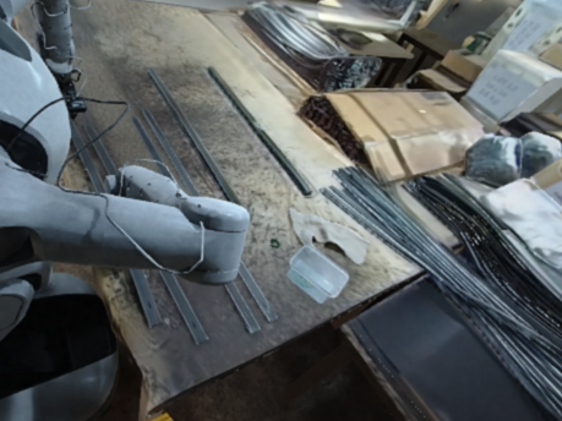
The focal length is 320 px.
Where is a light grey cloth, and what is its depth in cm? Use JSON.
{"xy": [323, 228], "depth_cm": 116.9}
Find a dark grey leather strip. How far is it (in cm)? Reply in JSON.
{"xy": [143, 286], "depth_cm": 83.1}
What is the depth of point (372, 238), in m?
1.240
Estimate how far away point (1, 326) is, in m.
0.776
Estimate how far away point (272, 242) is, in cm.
107.7
